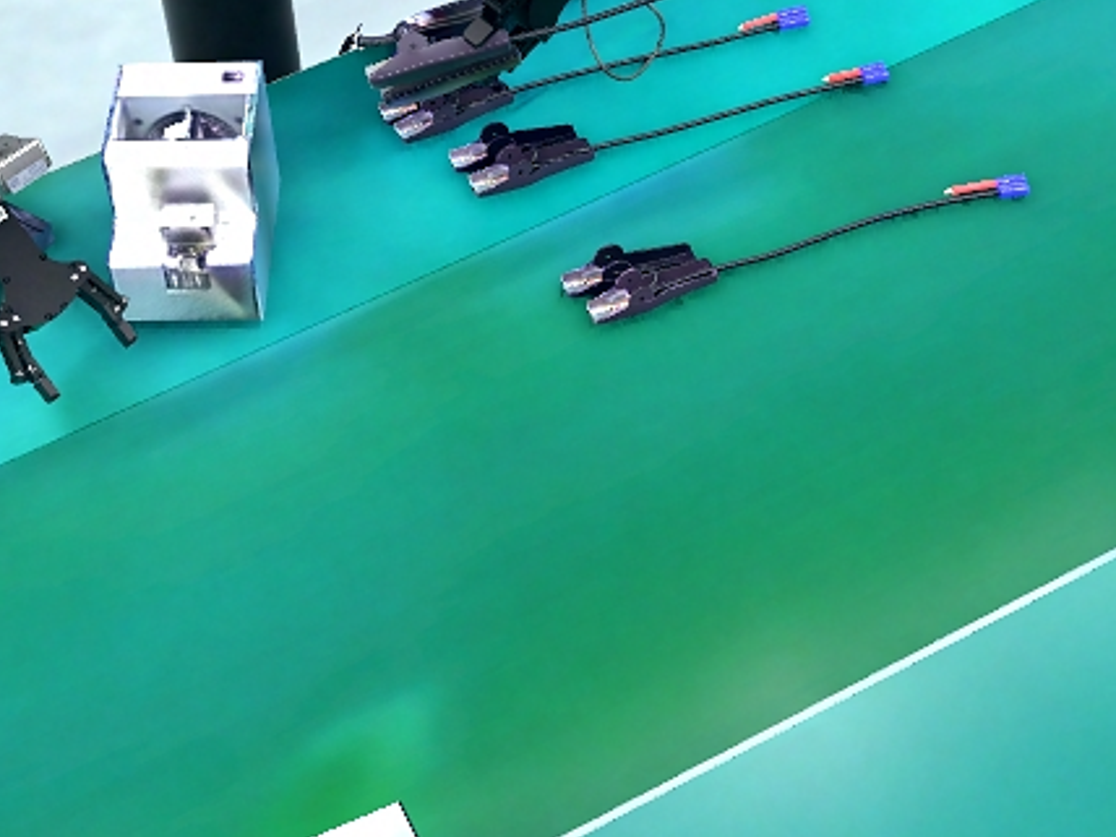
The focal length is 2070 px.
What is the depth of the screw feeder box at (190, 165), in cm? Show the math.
Real size: about 21.9 cm
Opposite edges: (190, 63), (190, 320)
Size in pixels = 320 - 63 = 257 px
Depth = focal length * real size / size in pixels = 2070 * 21.9 / 257 = 176.4 cm
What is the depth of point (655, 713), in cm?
150.9
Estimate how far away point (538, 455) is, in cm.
166.9
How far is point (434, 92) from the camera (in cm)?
168.4
